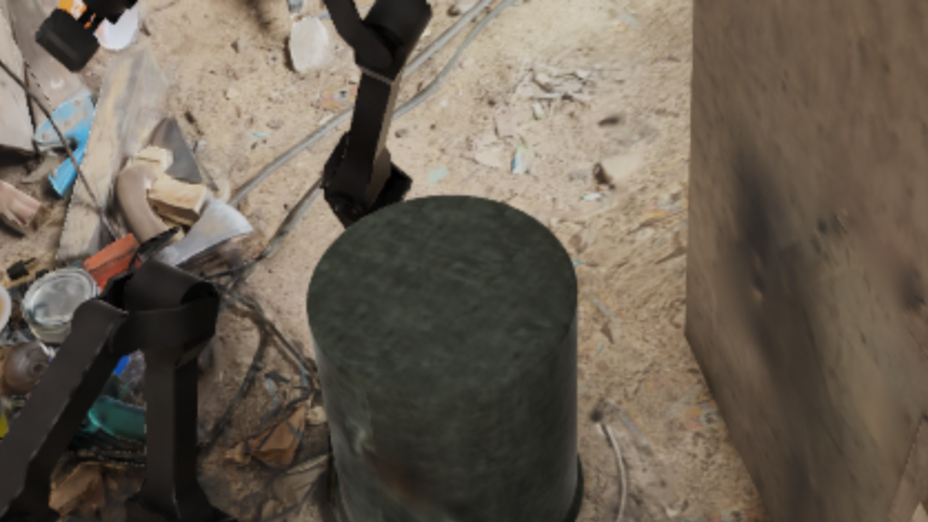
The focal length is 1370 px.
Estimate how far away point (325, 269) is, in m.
1.308
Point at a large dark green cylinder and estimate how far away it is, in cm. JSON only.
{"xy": [436, 483], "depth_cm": 130.5}
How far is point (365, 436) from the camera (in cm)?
129.8
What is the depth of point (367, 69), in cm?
137.7
